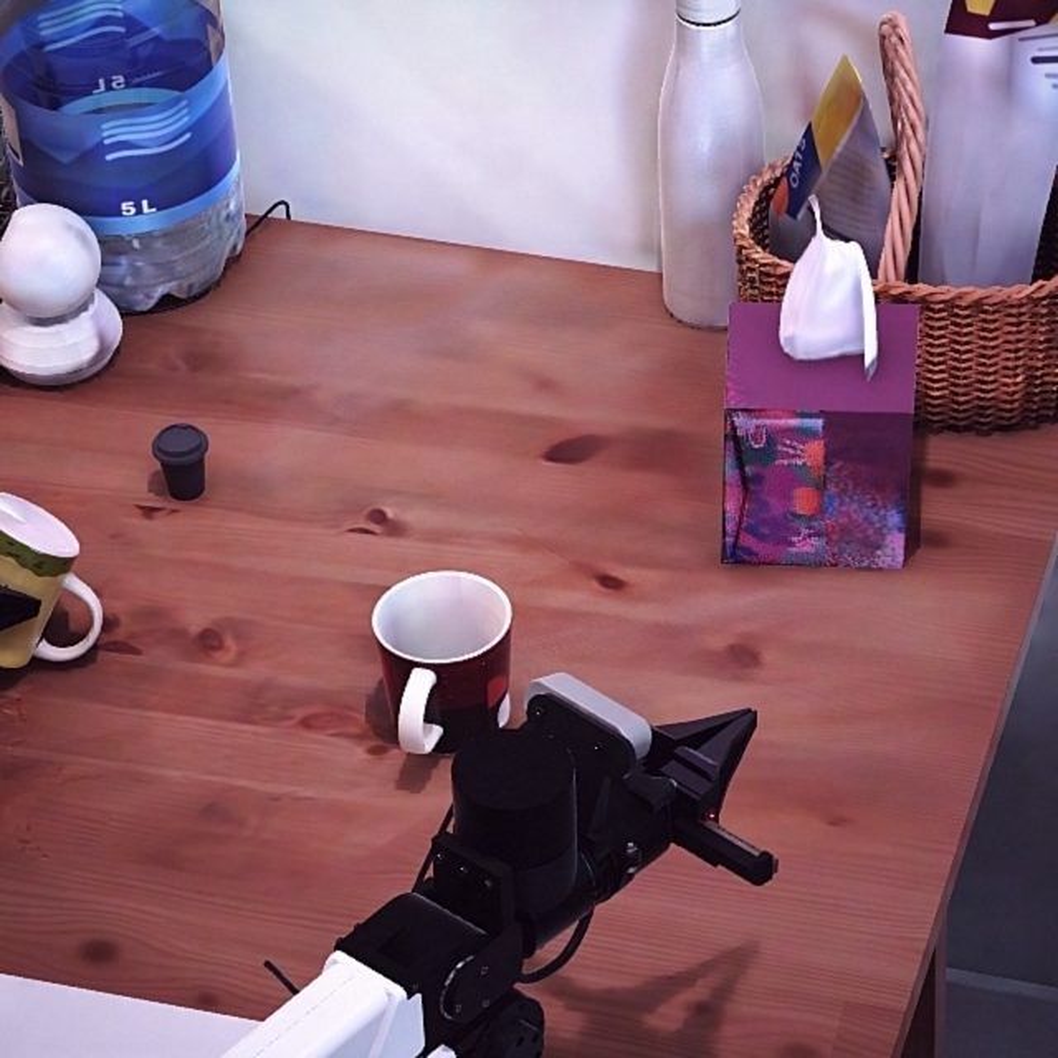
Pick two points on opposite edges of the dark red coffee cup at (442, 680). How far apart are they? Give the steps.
Actual size ≈ 10.7 cm
Edges: (442, 571), (442, 753)
Size in the image = 753 − 571 = 182 px
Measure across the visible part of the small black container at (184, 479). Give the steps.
Actual size ≈ 2.5 cm
Edges: (165, 483), (204, 476)
Size in the image = √((204 − 165)² + (483 − 476)²) = 40 px
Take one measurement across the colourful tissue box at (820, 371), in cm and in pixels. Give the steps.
Actual size ≈ 20.9 cm
Edges: (812, 565), (827, 238)
Size in the image = √((827 − 812)² + (565 − 238)²) = 327 px
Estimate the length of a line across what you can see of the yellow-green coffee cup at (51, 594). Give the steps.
Actual size ≈ 8.9 cm
Edges: (51, 515), (51, 660)
Size in the image = 660 − 515 = 145 px
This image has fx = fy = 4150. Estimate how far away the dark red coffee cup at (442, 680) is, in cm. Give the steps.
Distance from the camera = focal length × actual size ÷ size in the image = 4150 × 10.7 ÷ 182 = 244.0 cm
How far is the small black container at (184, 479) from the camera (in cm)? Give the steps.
Distance from the camera = focal length × actual size ÷ size in the image = 4150 × 2.5 ÷ 40 = 259.4 cm
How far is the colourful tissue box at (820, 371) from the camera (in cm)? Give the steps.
Distance from the camera = focal length × actual size ÷ size in the image = 4150 × 20.9 ÷ 327 = 265.2 cm
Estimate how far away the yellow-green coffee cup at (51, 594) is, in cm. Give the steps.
Distance from the camera = focal length × actual size ÷ size in the image = 4150 × 8.9 ÷ 145 = 254.7 cm
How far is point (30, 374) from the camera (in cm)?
273.4
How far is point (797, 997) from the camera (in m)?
2.284
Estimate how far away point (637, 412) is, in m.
2.694
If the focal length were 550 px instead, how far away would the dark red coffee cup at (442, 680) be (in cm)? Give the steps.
Distance from the camera = focal length × actual size ÷ size in the image = 550 × 10.7 ÷ 182 = 32.3 cm
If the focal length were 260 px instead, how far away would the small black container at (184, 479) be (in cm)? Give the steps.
Distance from the camera = focal length × actual size ÷ size in the image = 260 × 2.5 ÷ 40 = 16.2 cm
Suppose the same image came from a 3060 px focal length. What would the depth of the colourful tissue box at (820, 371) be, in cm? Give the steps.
Distance from the camera = focal length × actual size ÷ size in the image = 3060 × 20.9 ÷ 327 = 195.6 cm
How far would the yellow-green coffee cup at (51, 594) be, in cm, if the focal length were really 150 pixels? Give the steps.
Distance from the camera = focal length × actual size ÷ size in the image = 150 × 8.9 ÷ 145 = 9.2 cm
